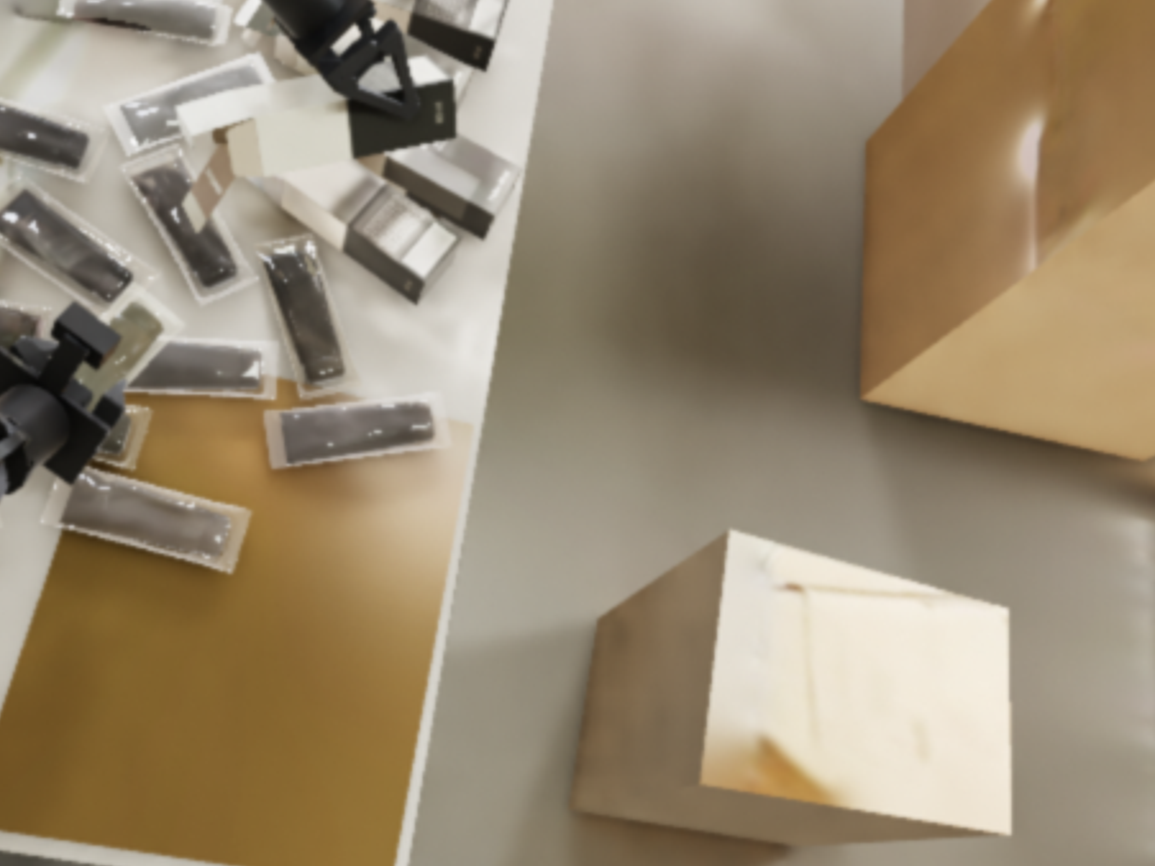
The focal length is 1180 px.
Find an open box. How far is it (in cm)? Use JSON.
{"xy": [403, 254], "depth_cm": 110.9}
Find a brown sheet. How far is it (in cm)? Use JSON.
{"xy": [272, 662], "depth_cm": 101.3}
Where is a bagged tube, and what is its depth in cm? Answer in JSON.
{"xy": [88, 495], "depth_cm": 101.3}
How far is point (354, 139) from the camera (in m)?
0.942
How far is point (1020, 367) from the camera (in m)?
1.889
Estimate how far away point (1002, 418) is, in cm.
206.6
